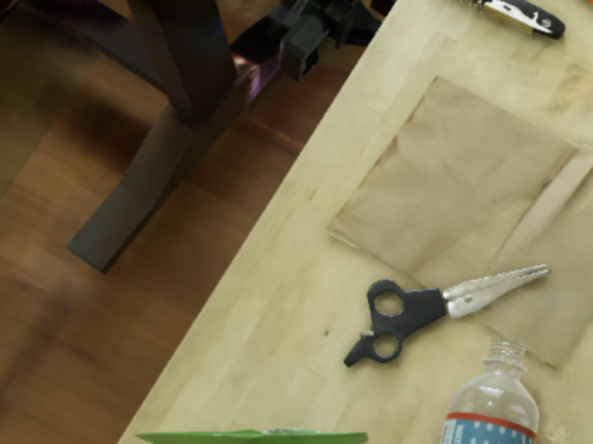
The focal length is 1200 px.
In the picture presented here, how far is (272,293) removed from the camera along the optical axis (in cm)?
93.1

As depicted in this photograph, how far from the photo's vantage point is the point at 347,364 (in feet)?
2.943

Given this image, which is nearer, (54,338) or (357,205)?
(357,205)

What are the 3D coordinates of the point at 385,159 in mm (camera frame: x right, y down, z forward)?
(72, -51, 964)

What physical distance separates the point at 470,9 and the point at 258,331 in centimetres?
33.3

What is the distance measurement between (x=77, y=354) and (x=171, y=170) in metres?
0.323

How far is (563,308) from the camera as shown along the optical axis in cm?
89.9

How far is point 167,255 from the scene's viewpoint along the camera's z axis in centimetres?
194.1

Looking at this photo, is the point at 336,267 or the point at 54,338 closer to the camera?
the point at 336,267

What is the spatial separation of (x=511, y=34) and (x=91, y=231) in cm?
99.7

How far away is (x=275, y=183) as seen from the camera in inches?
77.53

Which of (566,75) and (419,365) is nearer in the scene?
(419,365)

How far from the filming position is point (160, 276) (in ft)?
6.327

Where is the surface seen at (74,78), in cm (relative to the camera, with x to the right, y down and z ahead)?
(-38.0, -24.7, 209.1)

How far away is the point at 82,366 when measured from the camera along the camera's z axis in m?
1.884

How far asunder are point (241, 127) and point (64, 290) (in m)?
0.390

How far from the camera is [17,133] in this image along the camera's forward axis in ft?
6.762
